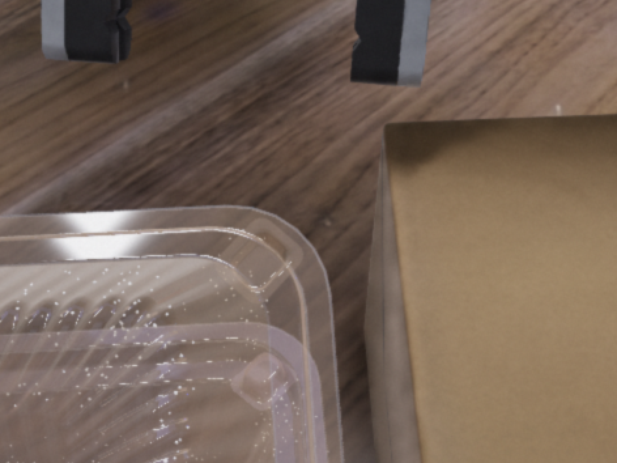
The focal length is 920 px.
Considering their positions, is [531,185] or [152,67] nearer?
[531,185]

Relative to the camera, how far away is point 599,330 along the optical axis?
17.1cm

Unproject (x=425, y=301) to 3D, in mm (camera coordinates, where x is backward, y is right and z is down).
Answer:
(-175, 22, 13)

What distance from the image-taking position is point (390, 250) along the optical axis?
198 millimetres

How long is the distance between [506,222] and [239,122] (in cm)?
16.2

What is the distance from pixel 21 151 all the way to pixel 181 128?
0.056 meters

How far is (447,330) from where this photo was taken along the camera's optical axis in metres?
0.171

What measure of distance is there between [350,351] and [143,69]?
0.146 metres

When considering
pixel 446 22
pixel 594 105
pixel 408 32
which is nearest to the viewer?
pixel 408 32

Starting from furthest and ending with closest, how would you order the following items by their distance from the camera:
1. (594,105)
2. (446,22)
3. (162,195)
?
(446,22) > (594,105) > (162,195)

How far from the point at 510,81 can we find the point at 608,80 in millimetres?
37

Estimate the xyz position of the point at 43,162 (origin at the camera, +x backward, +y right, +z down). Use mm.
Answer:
(-318, -92, -24)

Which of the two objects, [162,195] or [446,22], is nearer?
[162,195]

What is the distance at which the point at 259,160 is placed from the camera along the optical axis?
32.0 centimetres

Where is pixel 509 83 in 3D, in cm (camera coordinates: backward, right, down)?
(-34.8, 7.6, -5.6)

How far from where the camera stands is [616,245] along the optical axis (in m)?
0.184

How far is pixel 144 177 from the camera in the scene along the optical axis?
314mm

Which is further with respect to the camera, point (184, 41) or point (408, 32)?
point (184, 41)

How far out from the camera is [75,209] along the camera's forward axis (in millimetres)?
304

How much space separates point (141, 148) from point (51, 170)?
0.032 meters

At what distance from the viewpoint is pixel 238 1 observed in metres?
0.378

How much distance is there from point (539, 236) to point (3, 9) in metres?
0.269

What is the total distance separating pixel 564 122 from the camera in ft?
0.685
